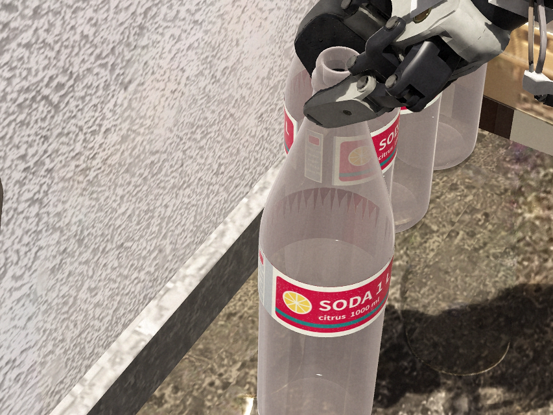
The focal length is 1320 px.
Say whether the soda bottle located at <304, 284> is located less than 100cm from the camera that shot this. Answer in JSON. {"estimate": true}
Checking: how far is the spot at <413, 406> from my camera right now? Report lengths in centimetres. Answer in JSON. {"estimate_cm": 97.9}
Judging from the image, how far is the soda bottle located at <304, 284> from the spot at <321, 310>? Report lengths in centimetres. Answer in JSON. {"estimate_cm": 2.3}
